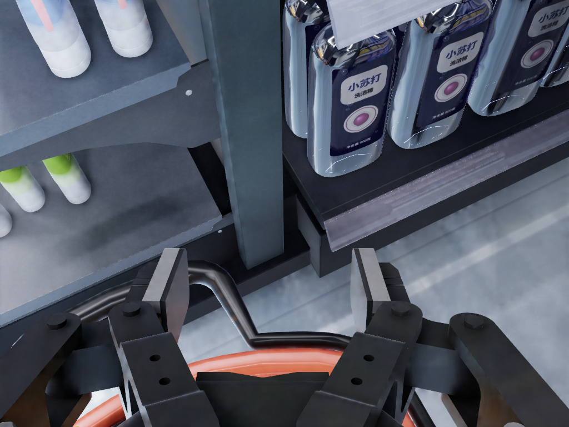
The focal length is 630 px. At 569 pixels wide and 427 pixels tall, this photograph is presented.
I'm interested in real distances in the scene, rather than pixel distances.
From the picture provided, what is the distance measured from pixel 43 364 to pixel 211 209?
22.99 inches

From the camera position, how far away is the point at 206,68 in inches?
20.17

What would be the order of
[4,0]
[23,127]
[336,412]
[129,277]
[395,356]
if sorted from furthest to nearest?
[129,277] > [4,0] > [23,127] > [395,356] > [336,412]

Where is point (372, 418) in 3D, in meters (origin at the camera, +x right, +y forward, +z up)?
(0.017, 0.125, -0.041)

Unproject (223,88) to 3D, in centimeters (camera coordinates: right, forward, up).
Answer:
(-5.0, 50.9, 10.1)

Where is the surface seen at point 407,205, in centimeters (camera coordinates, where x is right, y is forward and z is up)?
(14.7, 74.8, 0.9)

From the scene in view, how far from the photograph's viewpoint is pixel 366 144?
703 mm

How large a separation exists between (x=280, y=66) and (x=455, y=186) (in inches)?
13.23

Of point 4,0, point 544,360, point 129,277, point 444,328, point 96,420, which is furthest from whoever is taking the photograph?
point 544,360

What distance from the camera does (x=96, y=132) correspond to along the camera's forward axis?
51.5 cm

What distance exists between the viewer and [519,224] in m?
0.896

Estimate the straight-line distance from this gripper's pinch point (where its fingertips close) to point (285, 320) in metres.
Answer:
0.641

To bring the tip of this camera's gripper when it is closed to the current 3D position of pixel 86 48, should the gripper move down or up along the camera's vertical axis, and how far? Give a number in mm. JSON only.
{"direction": "up", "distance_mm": 150}

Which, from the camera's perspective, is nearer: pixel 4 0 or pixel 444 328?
pixel 444 328

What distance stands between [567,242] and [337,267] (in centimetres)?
32.6

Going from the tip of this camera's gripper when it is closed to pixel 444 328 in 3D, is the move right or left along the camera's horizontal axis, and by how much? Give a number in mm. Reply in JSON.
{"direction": "right", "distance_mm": 48}

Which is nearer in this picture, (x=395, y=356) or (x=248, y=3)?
(x=395, y=356)

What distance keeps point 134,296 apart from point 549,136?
28.23 inches

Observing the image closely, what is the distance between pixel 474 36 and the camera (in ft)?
2.022

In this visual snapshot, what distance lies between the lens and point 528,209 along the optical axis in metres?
0.907

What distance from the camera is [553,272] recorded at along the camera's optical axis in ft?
2.818

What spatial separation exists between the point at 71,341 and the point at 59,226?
1.984 ft

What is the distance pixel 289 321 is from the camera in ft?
2.759

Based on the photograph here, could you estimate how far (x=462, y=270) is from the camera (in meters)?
0.866

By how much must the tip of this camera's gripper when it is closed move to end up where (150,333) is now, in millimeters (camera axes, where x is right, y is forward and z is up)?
(-29, -52, -9)

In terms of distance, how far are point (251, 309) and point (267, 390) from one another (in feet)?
2.352

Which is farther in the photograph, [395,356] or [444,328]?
[444,328]
